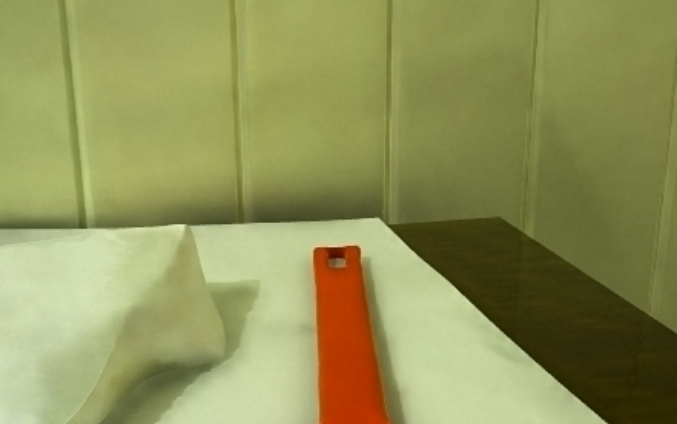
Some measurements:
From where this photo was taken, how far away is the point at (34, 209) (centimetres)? 46.1 cm
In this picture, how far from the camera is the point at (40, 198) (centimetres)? 46.1 cm
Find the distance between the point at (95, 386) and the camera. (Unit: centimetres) 25.0 cm
